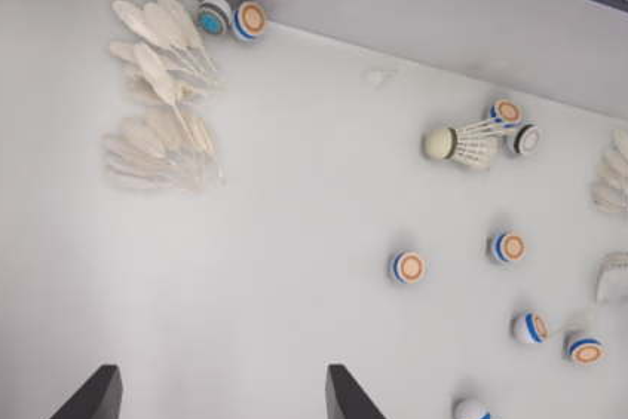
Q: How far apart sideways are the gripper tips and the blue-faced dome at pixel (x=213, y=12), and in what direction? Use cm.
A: Left 2 centimetres.
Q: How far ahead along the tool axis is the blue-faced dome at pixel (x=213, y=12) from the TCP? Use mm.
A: 326 millimetres.
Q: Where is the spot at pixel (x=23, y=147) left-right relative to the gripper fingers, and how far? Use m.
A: Left 0.16 metres.
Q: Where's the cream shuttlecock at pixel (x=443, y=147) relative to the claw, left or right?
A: Right.
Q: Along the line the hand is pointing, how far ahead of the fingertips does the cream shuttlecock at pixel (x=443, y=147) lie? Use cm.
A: 32 centimetres.
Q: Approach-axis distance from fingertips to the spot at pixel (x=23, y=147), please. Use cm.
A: 26 centimetres.
